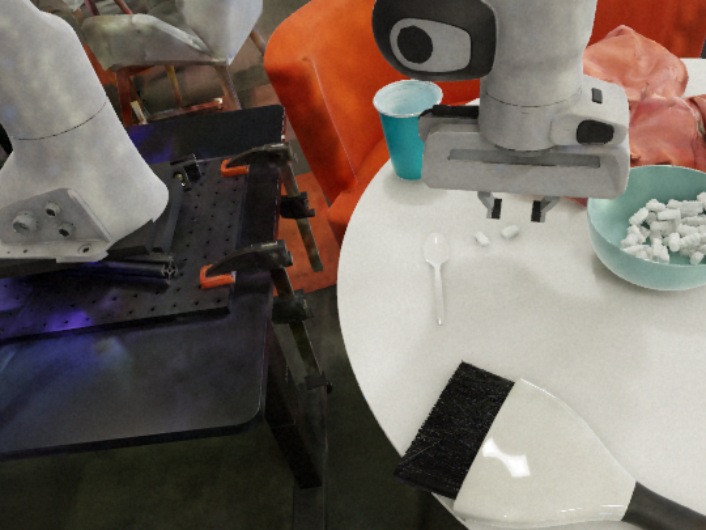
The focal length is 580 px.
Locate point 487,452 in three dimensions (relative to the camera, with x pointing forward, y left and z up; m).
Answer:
(0.504, -0.118, -0.165)

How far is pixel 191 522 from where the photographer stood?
130.6cm

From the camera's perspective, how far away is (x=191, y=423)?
22.03 inches

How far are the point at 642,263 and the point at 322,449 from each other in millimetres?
920

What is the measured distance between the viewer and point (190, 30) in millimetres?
2188

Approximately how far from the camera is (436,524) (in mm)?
1218

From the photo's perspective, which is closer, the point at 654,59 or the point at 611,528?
the point at 611,528

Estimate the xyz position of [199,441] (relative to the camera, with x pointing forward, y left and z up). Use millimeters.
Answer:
(1453, 386, -444)

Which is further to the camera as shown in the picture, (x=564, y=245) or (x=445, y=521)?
(x=445, y=521)

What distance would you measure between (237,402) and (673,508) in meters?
0.391

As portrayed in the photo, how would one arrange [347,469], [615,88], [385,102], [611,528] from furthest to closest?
[347,469]
[385,102]
[615,88]
[611,528]

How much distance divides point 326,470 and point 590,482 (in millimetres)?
906

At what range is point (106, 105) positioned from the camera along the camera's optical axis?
649 millimetres

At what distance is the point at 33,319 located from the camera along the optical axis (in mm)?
677

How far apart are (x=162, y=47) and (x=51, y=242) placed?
1514mm

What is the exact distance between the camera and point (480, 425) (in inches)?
20.91

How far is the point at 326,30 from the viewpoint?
1.276m
